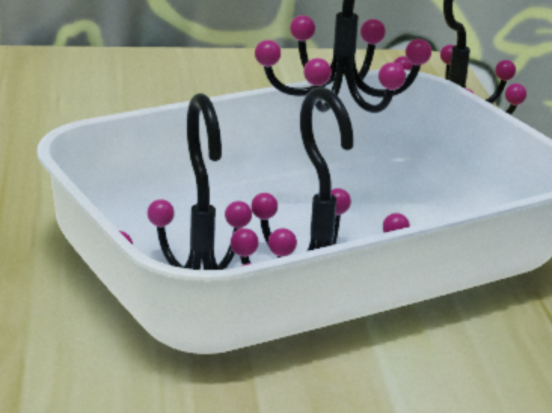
Compute the depth of the black hook at (302, 23) in camera coordinates.
1003 mm
How much distance lies between the spot at (30, 354) and the black hook at (302, 23), point to point?
337 mm
What margin of depth does the spot at (377, 130) have over the spot at (199, 190)?
230 mm
Do you think the spot at (70, 383) or the spot at (113, 97) is closer to the camera?
The spot at (70, 383)
